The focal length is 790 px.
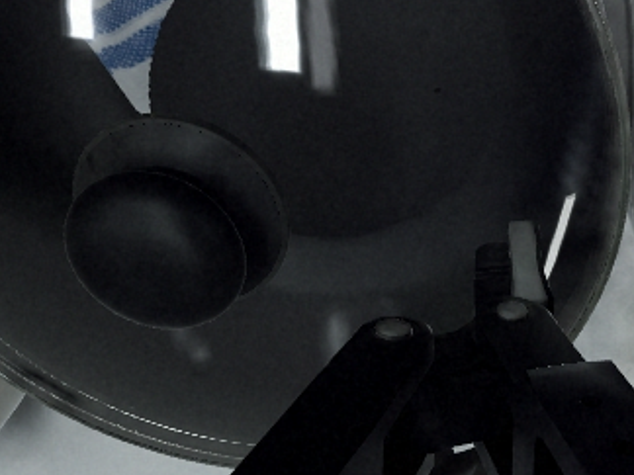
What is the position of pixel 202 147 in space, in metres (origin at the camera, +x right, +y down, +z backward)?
(-0.028, -0.023, -0.211)

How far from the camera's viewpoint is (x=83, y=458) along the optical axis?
1.660 ft

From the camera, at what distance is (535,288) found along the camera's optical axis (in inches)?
5.05

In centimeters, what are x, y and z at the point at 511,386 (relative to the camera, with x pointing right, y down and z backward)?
(2.6, 2.0, -10.3)

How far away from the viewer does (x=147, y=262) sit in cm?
20.3

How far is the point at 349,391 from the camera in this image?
4.12 inches

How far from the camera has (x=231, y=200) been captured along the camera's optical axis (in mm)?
214

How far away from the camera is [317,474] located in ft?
0.296

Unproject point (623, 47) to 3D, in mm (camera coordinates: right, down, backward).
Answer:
(119, -74, -295)

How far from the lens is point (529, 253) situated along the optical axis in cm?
14.1

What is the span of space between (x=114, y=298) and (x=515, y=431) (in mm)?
135

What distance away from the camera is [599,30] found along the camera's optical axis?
0.192 m

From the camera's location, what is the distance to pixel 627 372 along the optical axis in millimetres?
375
